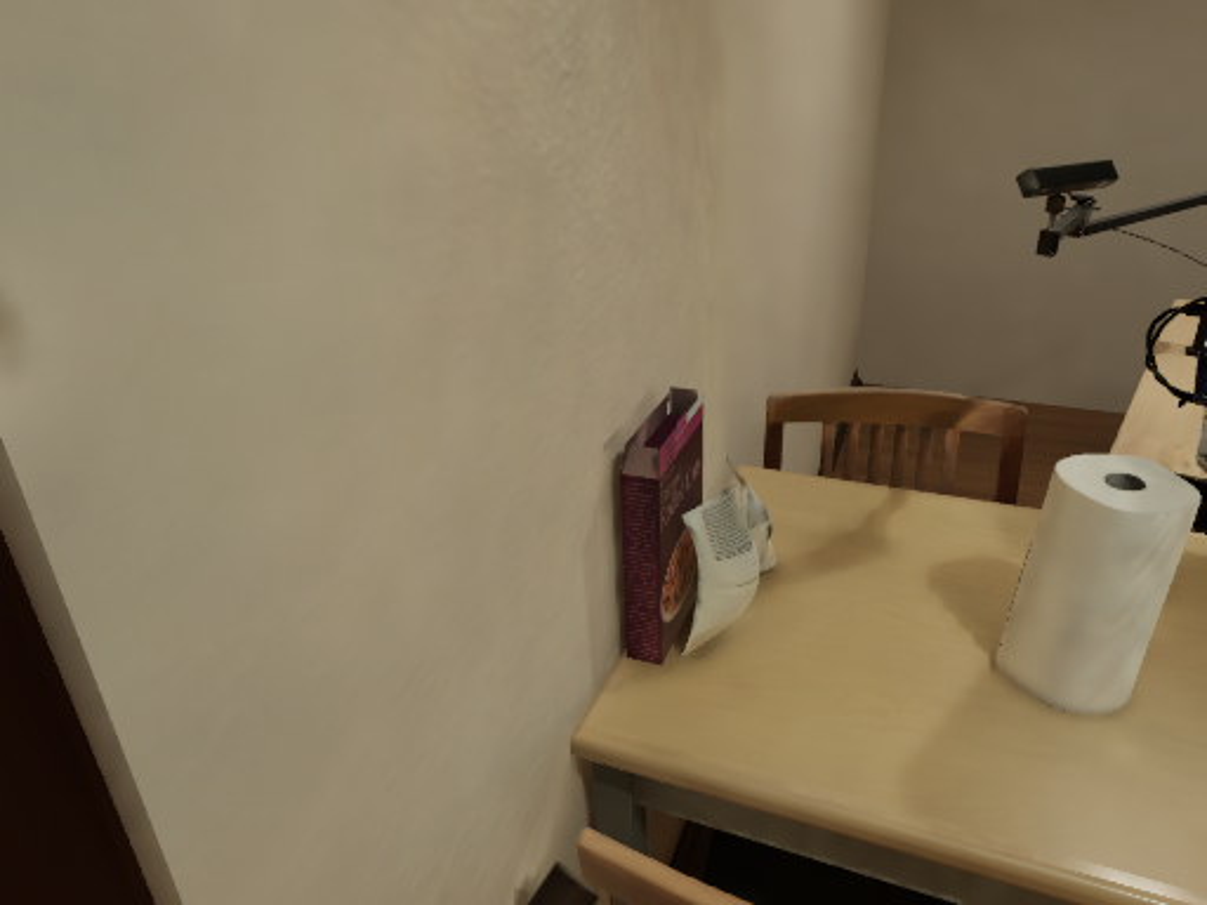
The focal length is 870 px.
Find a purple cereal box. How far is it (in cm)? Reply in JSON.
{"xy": [647, 474], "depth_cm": 101.3}
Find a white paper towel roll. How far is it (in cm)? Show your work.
Pixel: (1095, 663)
Endpoints: (1053, 706), (1136, 457)
Span in pixels = sqrt((1136 - 1053)**2 + (706 - 457)**2) = 262 px
True span ~ 30.8 cm
Distance = focal length * true span / span in pixels = 870 * 30.8 / 262 = 102.3 cm
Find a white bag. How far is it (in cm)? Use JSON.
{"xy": [729, 536], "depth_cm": 112.1}
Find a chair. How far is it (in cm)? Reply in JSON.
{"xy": [847, 404], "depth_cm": 167.1}
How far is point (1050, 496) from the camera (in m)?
0.981
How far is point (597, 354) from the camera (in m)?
0.951
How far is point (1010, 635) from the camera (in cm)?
106.9
